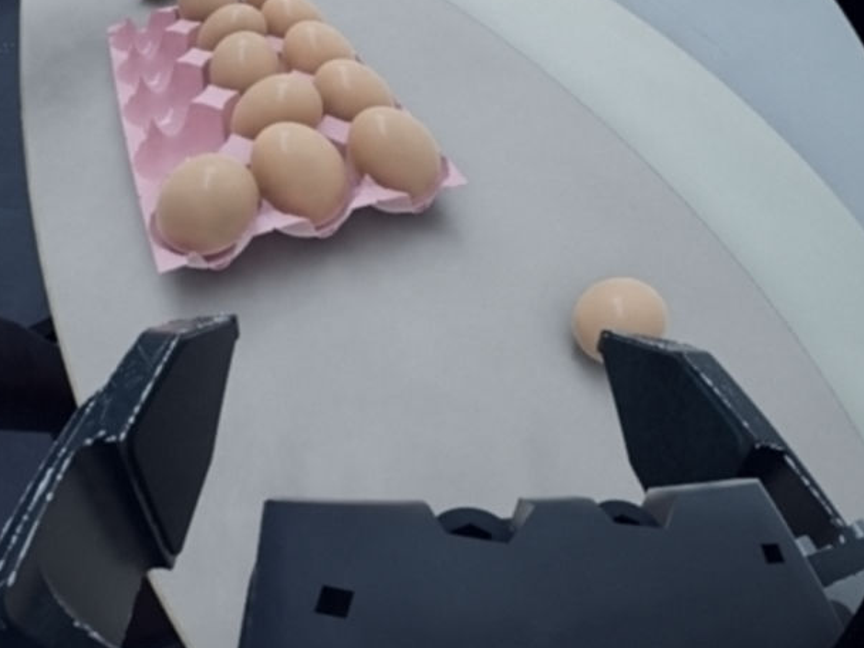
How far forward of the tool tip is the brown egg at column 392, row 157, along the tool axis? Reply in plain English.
The axial distance from the jaws to the brown egg at column 392, row 157 is 12.2 centimetres.

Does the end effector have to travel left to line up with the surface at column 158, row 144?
yes

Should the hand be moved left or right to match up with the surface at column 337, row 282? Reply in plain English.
The lateral correction needed for the surface at column 337, row 282 is to the left.

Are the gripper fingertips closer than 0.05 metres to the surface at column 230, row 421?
no

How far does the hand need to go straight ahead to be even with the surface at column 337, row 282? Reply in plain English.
Along the tool axis, the surface at column 337, row 282 sits beyond the tool tip by 10.7 centimetres.

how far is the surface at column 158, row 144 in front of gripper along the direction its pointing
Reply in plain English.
The axial distance from the jaws to the surface at column 158, row 144 is 15.0 centimetres.

